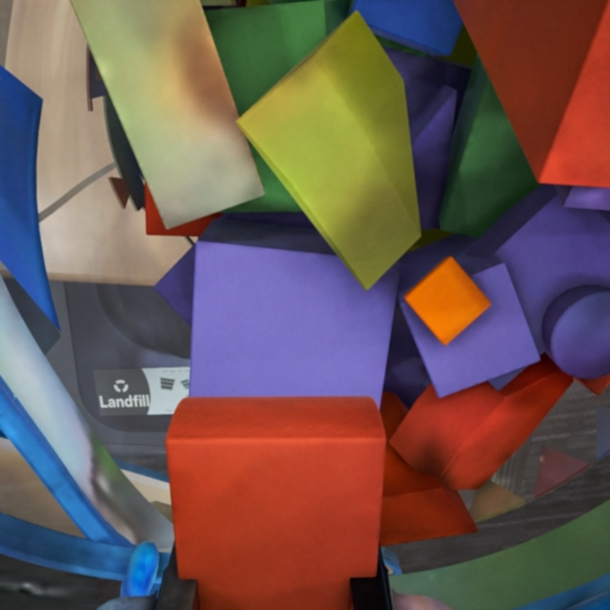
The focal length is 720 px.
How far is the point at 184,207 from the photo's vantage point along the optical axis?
230mm

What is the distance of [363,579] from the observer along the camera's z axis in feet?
0.43

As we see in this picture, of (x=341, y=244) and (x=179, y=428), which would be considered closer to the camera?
(x=179, y=428)

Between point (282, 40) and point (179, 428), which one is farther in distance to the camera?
point (282, 40)

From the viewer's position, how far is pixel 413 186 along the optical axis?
0.747 ft

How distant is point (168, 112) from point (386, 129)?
6.6 centimetres

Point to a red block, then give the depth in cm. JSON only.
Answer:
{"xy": [291, 480], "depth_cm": 12.0}

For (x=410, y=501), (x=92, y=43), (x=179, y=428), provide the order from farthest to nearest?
1. (x=410, y=501)
2. (x=92, y=43)
3. (x=179, y=428)

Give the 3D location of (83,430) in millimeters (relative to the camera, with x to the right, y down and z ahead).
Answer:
(-79, 45, 256)

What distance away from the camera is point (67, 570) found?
230 mm

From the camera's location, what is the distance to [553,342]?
244 millimetres

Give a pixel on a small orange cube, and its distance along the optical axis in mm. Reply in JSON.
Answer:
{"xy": [453, 299], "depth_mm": 231}

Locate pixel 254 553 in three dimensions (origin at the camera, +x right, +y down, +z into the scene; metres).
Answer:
(-0.009, 0.044, 0.128)

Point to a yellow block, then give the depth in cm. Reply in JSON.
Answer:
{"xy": [351, 161], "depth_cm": 21.4}

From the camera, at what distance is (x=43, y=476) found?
0.23 m

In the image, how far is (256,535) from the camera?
126 millimetres

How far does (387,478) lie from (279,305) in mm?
80

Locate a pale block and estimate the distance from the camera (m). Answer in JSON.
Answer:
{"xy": [184, 83], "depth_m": 0.213}

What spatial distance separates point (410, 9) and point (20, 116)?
0.14m

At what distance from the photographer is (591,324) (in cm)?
24.2

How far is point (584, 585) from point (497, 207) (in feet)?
0.45
